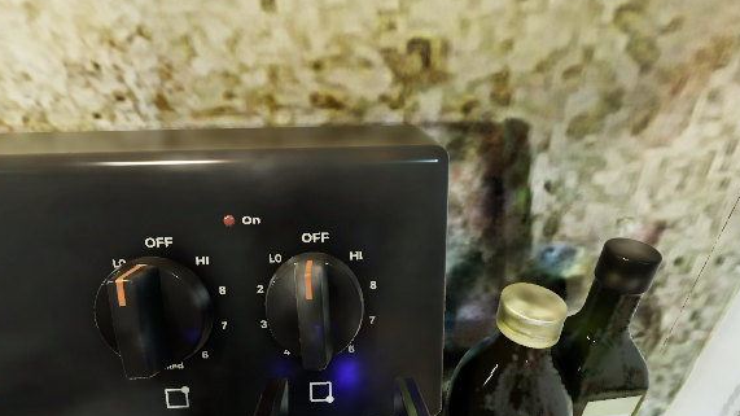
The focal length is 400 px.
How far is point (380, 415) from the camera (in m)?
0.213
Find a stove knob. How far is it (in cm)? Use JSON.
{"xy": [314, 307], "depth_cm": 16.7}
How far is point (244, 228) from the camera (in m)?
0.190
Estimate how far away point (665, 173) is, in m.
0.279
